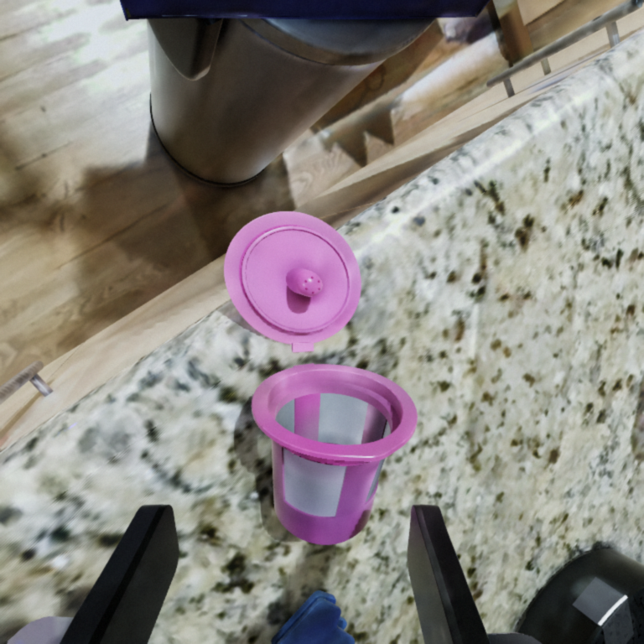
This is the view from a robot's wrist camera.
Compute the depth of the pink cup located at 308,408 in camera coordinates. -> 14.5 cm
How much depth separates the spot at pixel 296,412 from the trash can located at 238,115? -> 36.5 cm
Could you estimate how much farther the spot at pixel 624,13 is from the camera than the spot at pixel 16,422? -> 6.2 cm
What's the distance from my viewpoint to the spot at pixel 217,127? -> 57.2 cm
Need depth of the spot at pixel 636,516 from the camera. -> 25.5 cm
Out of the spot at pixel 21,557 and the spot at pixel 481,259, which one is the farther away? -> the spot at pixel 481,259
